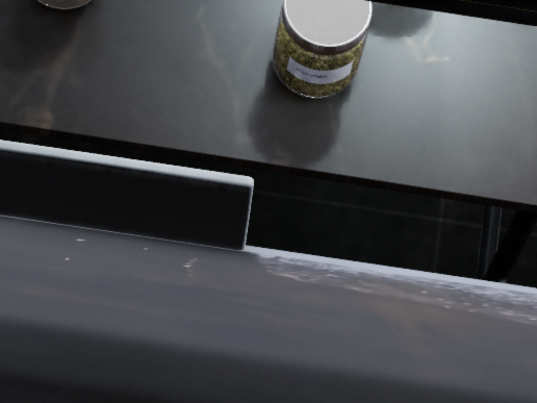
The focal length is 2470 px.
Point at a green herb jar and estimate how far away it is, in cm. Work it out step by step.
Position in the image: (302, 65)
Opposite edges: (273, 45), (358, 67)
Size in pixels = √((358 - 273)² + (67 - 45)²) = 88 px
True size ≈ 7.8 cm
Depth = focal length · true size / size in pixels = 2470 · 7.8 / 88 = 218.9 cm
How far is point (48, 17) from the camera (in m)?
2.254
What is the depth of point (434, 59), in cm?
226.0
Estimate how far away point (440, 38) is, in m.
2.268
